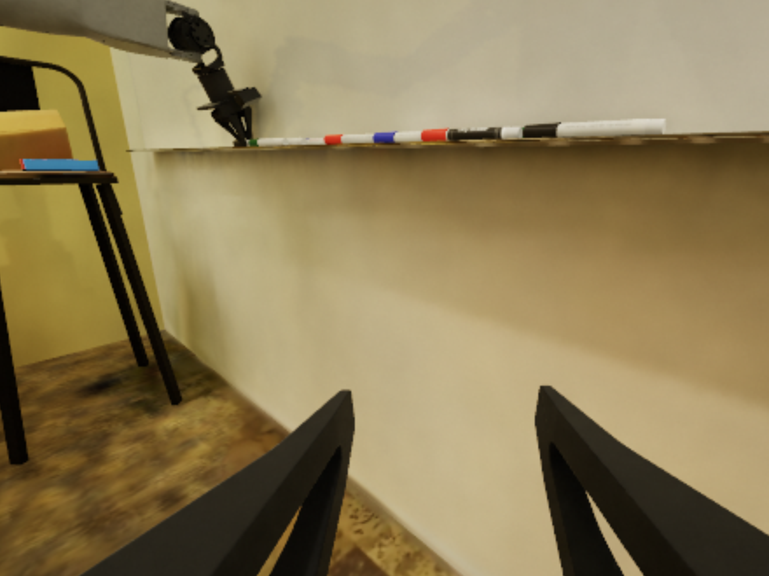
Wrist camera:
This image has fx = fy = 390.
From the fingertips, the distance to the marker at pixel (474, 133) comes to 0.416 meters.
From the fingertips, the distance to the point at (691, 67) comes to 0.417 meters.
